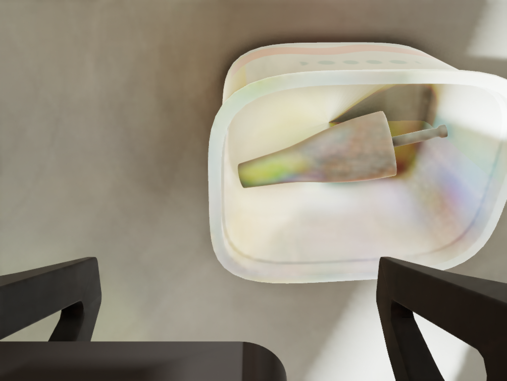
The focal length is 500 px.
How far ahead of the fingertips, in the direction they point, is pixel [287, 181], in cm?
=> 9.0 centimetres
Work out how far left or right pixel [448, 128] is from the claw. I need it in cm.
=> 9.0 centimetres to the right
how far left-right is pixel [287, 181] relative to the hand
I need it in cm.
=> 2.0 centimetres to the right
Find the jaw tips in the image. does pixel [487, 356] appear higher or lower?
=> lower
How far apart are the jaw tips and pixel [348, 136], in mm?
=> 97 millimetres
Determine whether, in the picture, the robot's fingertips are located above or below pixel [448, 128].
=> below
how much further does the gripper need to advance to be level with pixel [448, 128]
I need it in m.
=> 0.090 metres
